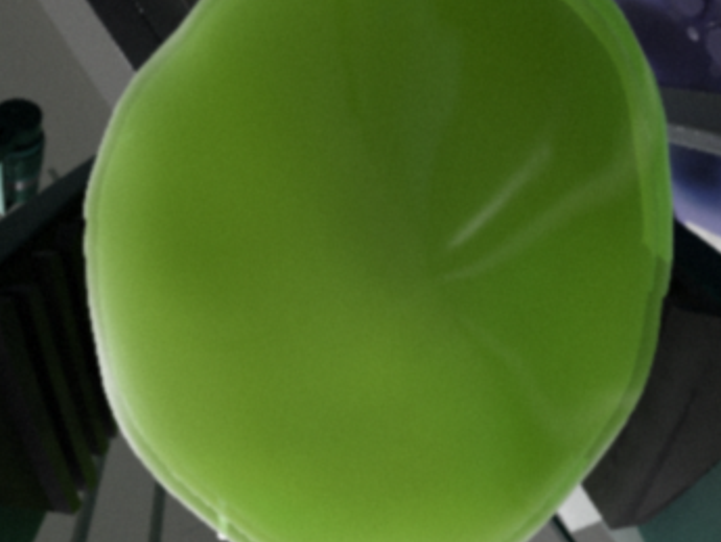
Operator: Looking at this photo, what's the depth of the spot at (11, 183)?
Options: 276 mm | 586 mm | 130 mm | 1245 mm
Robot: 586 mm
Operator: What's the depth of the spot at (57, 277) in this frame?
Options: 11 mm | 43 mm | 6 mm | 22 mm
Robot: 43 mm
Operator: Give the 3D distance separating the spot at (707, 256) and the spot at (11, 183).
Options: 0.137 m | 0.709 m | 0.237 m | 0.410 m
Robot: 0.709 m
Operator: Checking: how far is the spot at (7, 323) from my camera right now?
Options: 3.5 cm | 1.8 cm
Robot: 3.5 cm
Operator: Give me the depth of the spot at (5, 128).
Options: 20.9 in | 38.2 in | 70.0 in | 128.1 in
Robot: 20.9 in
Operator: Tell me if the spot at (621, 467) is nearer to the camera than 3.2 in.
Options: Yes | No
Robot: Yes
